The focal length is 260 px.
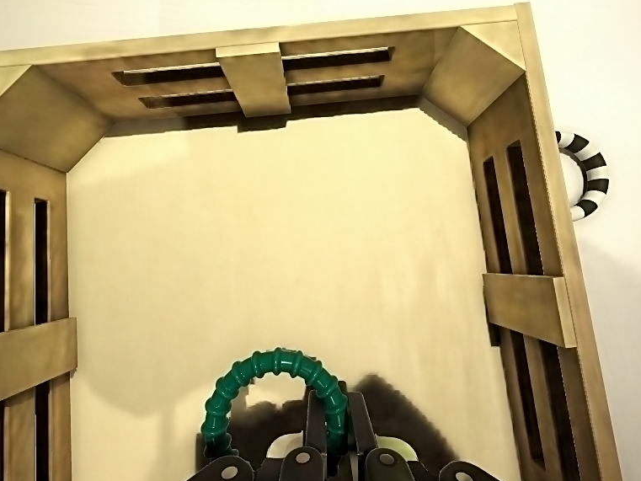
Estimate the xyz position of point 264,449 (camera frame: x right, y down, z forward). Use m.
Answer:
(-0.034, 0.125, 0.155)

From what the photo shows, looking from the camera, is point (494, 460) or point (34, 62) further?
point (494, 460)

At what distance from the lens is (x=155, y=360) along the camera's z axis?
160 mm

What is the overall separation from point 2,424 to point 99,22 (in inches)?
9.78

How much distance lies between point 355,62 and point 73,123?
0.549 feet

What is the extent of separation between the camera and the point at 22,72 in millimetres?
122

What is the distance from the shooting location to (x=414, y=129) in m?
0.174

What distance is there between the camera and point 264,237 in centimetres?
16.7

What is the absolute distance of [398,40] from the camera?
131 millimetres

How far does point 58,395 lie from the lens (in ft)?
0.494

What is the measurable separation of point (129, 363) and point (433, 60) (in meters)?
0.253

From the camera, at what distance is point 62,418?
0.152 m

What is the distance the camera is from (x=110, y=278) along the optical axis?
16.4cm

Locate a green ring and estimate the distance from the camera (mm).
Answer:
(244,374), 109 mm

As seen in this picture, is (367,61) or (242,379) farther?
(367,61)

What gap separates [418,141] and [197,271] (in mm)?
167

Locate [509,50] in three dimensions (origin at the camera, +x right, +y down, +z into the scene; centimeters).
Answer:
(9.0, -9.1, 12.4)

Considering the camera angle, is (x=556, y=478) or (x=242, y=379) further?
(x=556, y=478)
